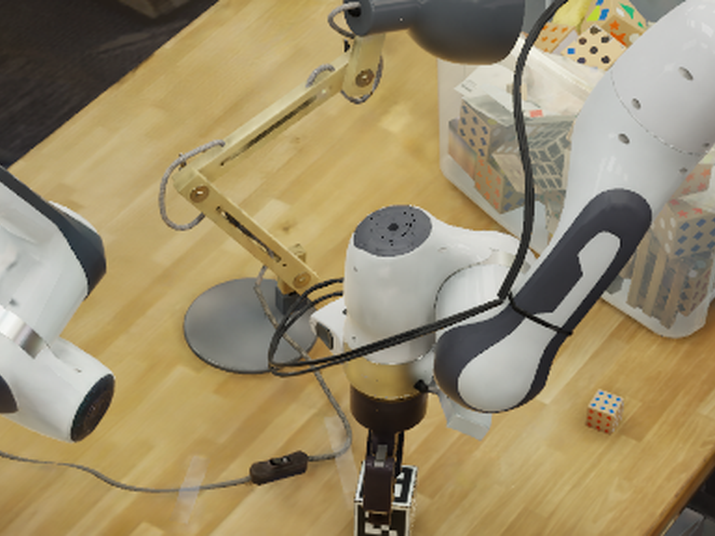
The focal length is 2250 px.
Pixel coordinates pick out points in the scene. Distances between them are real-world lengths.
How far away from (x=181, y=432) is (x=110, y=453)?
0.08 m

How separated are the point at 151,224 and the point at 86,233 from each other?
0.64 m

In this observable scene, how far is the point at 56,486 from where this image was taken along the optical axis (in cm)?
230.4

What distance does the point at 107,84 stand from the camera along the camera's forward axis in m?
4.00

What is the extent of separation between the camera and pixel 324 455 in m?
2.33

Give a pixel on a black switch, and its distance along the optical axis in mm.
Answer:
(265,475), 2298 mm

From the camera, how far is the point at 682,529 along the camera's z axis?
3.05 meters

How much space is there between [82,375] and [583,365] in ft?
2.18

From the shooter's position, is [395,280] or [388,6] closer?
[395,280]

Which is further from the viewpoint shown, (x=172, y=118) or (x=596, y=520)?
(x=172, y=118)

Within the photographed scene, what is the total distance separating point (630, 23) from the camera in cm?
261.5

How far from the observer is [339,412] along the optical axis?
7.767 ft

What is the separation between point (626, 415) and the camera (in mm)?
2387

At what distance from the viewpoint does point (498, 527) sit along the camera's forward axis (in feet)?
7.44

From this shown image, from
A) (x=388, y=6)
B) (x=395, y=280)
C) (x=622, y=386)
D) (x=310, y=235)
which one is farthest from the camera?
(x=310, y=235)

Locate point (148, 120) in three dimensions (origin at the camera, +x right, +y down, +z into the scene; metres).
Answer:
(-0.256, -0.181, 2.752)

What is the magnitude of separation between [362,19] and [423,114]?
1.759 feet

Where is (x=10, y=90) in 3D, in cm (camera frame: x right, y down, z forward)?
(-61.3, -31.4, 398.3)
